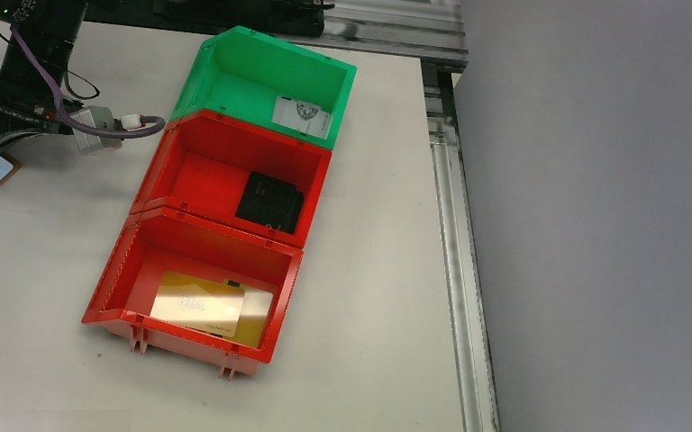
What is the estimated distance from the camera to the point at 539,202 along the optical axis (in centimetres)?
81.2

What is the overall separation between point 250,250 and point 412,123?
0.304 meters

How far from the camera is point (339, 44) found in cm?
99.1

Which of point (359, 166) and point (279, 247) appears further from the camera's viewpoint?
point (359, 166)

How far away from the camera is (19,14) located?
690mm

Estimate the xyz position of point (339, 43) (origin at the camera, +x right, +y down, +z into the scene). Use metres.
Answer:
(-0.009, -0.221, 0.992)

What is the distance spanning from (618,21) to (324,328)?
1.351 feet

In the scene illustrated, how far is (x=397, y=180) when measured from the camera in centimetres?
91.7

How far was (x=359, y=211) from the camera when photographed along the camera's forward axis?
0.885 meters

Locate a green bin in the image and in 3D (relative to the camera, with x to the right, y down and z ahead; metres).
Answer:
(236, 72), at (-0.130, -0.171, 0.922)

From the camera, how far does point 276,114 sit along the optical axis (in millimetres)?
911

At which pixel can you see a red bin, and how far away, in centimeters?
(270, 263), 77.5 centimeters

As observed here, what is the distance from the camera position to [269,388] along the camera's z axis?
76.9cm

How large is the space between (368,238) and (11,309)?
375 mm

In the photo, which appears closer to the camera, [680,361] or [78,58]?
[680,361]

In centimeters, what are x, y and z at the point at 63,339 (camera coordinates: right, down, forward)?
(-27.2, 11.9, 74.5)

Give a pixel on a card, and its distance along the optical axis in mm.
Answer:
[198,309], 784 mm

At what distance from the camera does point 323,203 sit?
34.61 inches

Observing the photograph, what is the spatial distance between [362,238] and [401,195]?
0.255 ft

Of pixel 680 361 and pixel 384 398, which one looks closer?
pixel 680 361
